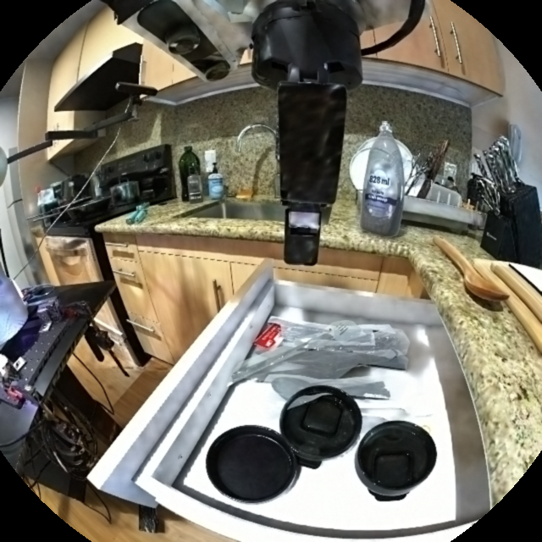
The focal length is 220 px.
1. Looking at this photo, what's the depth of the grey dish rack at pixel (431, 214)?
0.528 m.
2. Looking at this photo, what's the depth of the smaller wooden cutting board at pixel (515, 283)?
0.203 m.
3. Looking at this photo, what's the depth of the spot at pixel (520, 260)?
0.317 m.
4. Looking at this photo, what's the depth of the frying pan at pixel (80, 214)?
0.769 m.
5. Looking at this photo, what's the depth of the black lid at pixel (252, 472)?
0.170 m.
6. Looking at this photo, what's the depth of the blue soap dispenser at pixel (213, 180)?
0.971 m.
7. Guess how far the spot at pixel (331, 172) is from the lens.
0.090 m.
